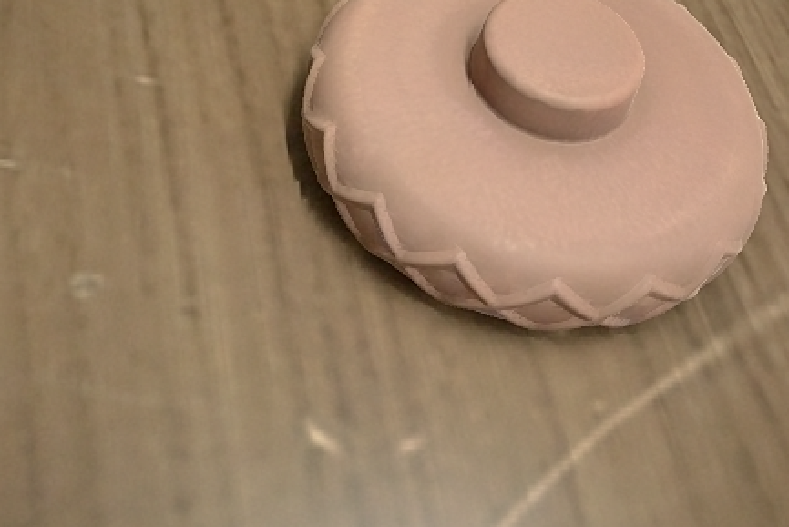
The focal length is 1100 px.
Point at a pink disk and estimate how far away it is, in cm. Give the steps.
Position in the image: (556, 197)
Edge pixels: (308, 66), (761, 203)
Apparent size = √((761 − 308)² + (203 − 66)²) = 473 px
True size ≈ 7.3 cm
Distance = focal length × true size ÷ apparent size = 1100 × 7.3 ÷ 473 = 17.0 cm
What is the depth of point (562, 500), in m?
0.15
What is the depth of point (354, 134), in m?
0.16
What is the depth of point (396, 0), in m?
0.18
